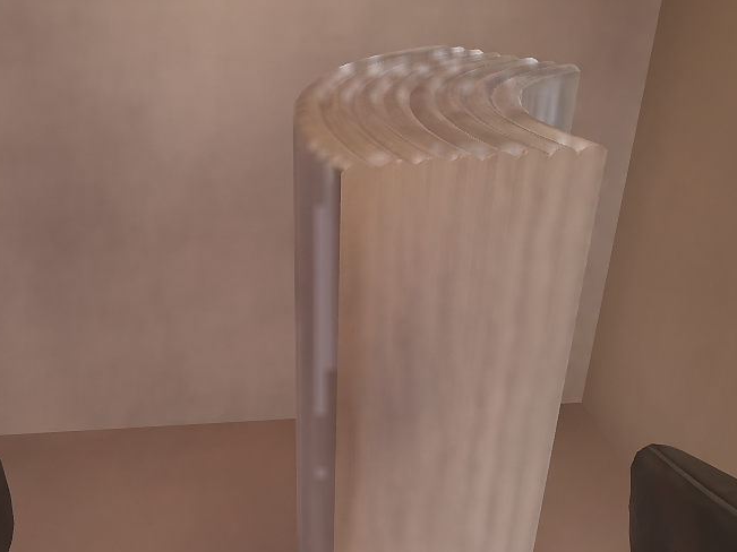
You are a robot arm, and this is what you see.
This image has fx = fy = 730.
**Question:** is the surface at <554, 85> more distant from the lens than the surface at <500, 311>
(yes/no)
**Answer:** yes

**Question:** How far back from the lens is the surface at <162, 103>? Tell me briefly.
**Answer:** Looks like 32.6 cm.

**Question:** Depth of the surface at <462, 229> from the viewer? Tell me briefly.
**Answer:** About 13.6 cm.

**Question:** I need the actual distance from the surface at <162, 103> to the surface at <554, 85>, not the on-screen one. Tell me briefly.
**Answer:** About 18.6 cm.

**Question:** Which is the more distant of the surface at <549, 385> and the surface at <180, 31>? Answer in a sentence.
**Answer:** I think the surface at <180, 31>.

